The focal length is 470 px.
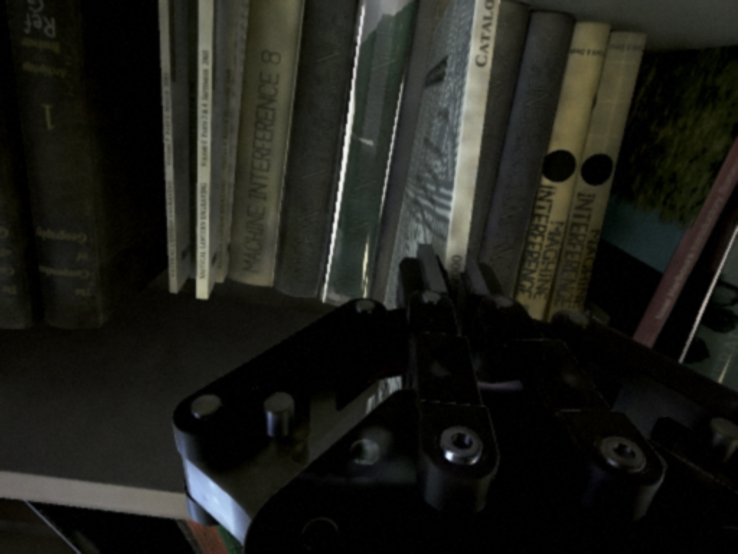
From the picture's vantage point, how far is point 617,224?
1.354 ft

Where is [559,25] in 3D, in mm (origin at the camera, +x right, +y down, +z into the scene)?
(136, -179, 332)

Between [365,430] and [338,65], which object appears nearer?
[365,430]

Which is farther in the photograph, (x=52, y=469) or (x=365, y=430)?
(x=52, y=469)

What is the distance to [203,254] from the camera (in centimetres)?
34.5

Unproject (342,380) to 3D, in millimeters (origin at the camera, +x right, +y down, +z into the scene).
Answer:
(-7, 28, 125)

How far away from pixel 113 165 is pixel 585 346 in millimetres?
354

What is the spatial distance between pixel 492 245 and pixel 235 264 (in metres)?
0.222

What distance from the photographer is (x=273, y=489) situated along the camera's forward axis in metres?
0.079

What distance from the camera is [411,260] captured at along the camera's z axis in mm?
159

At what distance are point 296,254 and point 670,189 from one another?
0.984 ft

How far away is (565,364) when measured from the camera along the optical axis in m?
0.096

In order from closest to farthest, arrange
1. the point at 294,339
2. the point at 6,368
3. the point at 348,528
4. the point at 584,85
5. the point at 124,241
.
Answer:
the point at 348,528, the point at 294,339, the point at 584,85, the point at 124,241, the point at 6,368

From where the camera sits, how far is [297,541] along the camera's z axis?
66 millimetres

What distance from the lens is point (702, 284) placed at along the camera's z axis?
354mm

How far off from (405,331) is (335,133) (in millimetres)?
274

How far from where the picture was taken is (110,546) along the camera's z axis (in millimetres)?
451
